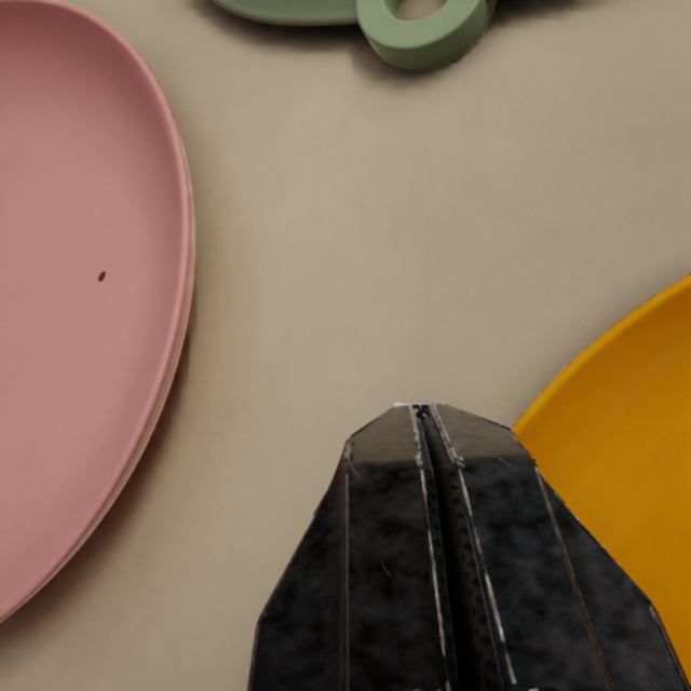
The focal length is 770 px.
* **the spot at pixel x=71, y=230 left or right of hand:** left
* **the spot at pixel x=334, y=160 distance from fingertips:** 10.7 cm
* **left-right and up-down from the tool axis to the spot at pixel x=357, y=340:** left: 0.8 cm, down: 2.5 cm
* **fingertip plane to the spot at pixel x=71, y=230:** 12.0 cm
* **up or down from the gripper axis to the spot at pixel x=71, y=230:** down
